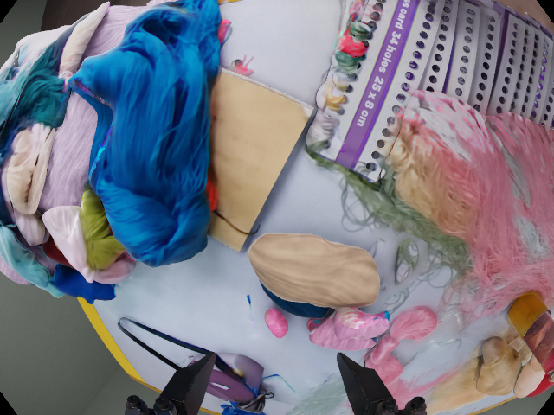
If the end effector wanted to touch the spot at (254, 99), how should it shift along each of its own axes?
23mm to the left / 221mm up / 84mm forward
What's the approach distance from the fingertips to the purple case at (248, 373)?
248mm
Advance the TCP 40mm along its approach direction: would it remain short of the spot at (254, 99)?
yes
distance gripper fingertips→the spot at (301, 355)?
307mm
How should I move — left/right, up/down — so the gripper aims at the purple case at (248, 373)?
57mm to the left / 222mm down
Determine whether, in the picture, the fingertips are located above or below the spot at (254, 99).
below
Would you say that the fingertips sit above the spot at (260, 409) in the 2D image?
yes
